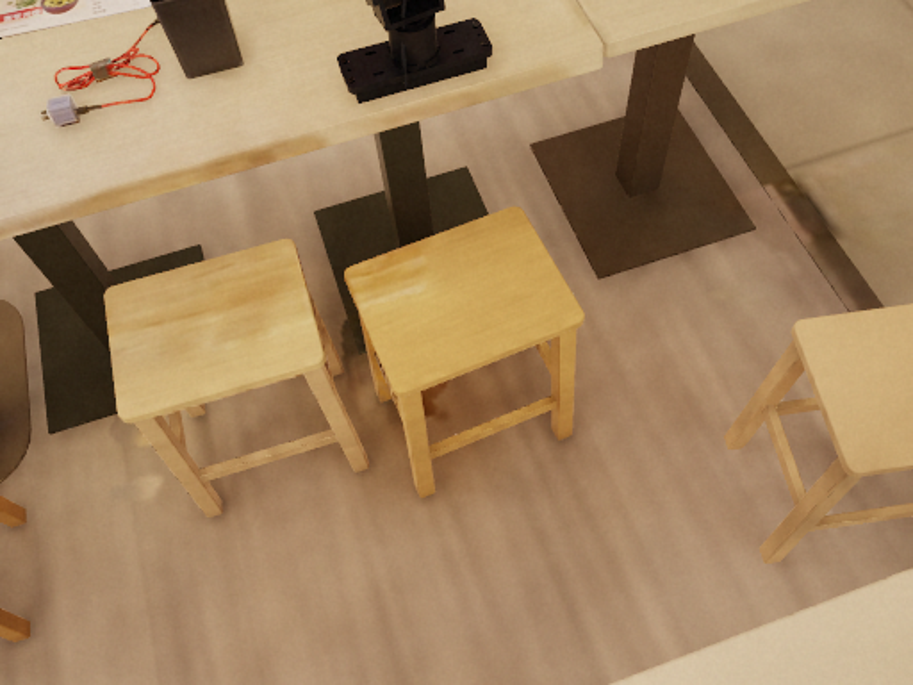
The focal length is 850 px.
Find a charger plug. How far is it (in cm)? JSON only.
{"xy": [54, 109], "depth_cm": 110.3}
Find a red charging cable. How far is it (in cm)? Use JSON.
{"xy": [109, 72], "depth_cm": 115.8}
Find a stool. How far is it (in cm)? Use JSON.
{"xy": [225, 354], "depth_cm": 129.4}
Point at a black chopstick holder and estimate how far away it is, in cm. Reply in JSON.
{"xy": [209, 47], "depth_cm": 112.3}
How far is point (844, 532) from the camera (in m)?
1.549
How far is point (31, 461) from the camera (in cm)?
170.7
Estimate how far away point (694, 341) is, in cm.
176.1
